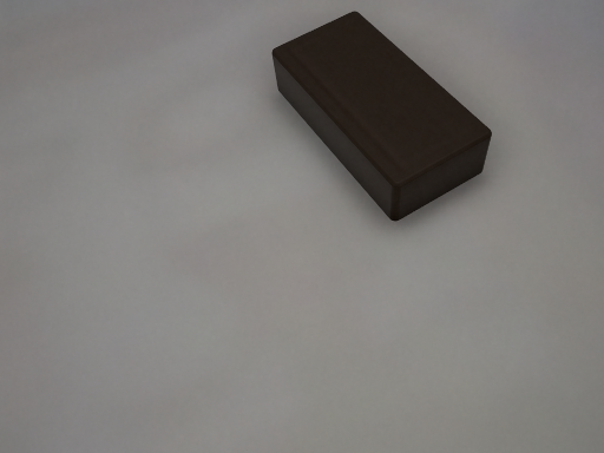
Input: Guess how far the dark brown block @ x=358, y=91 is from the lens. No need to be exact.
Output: 15 centimeters
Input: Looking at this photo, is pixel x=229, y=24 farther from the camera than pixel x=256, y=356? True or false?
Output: True
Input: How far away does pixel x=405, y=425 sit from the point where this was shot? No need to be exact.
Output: 12 centimeters
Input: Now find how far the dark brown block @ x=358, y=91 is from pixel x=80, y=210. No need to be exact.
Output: 8 centimeters
